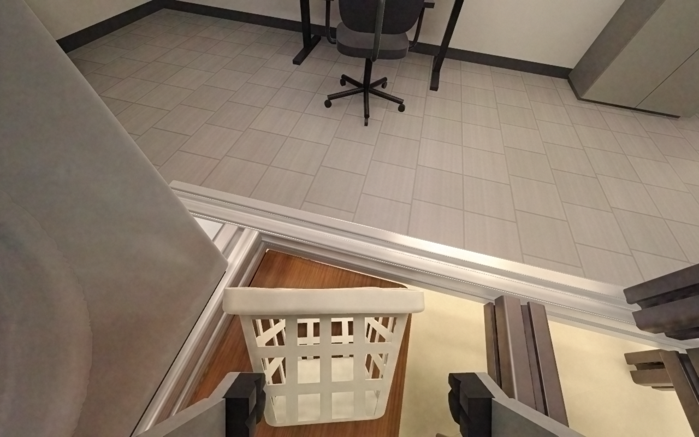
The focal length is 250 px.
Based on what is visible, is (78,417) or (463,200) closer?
(78,417)

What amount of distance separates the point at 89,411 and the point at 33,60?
164 millimetres

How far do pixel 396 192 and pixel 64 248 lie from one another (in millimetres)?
1470

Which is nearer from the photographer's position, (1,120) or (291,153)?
(1,120)

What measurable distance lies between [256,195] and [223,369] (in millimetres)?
1306

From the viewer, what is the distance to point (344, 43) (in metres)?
1.54

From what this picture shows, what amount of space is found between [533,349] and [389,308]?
18.6 centimetres

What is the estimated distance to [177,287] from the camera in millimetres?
171

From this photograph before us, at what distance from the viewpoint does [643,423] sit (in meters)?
0.32

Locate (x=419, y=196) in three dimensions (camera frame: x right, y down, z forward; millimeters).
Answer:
(422, -134, 1499)

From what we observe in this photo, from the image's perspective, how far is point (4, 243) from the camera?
89 millimetres

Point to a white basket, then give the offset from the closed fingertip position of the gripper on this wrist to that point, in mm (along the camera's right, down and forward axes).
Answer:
(327,395), offset (-14, 16, 17)

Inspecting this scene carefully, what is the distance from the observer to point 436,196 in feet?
4.95

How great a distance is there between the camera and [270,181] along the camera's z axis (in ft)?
4.90

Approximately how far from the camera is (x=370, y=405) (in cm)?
13.7

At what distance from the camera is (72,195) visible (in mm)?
100

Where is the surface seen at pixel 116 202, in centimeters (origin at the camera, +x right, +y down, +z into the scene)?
(-11.1, -0.8, 11.8)

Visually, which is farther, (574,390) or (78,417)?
(574,390)
